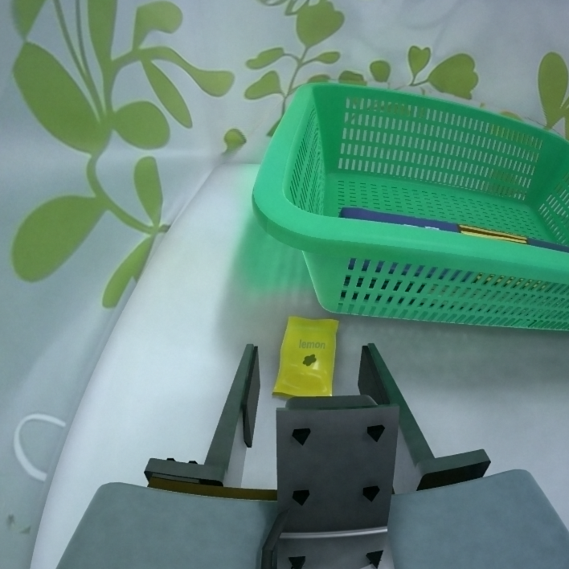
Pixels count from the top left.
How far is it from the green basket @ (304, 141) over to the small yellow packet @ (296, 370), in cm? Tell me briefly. Just about 16.4 centimetres.
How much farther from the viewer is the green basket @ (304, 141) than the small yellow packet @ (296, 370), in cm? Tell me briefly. 3.4 centimetres more distance.
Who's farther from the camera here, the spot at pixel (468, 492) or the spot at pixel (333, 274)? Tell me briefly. My answer is the spot at pixel (333, 274).
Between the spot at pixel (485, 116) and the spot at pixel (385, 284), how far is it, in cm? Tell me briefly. Around 25.5 centimetres, point to point.
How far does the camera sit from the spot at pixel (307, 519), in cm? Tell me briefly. Approximately 6.2 centimetres.
